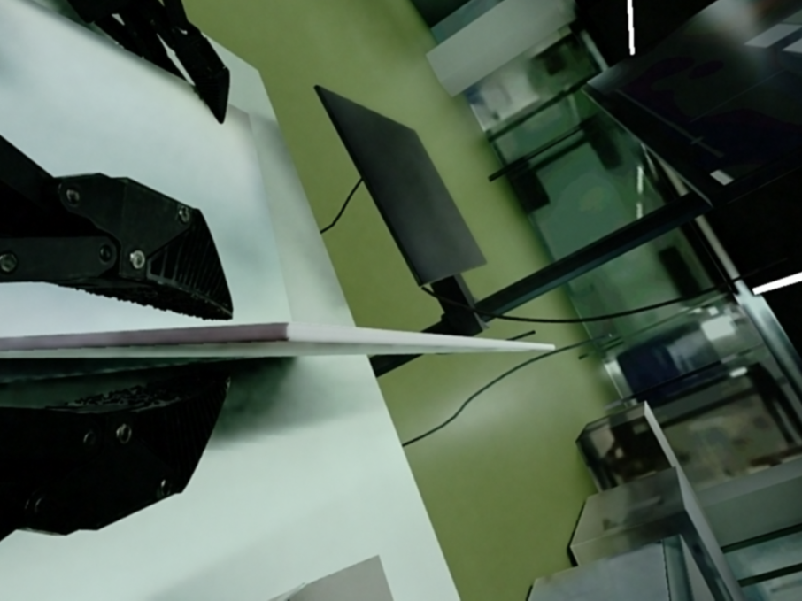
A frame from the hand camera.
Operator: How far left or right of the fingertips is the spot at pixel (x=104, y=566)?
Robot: left by 4 in
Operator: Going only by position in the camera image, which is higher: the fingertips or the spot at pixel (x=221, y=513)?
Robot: the fingertips
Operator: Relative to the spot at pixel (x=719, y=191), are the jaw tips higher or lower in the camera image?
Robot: lower
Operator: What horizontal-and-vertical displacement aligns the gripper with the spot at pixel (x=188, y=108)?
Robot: left by 7 in, up by 9 in
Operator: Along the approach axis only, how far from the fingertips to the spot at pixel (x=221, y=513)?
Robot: about 8 in
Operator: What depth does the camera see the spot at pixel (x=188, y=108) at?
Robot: about 20 in
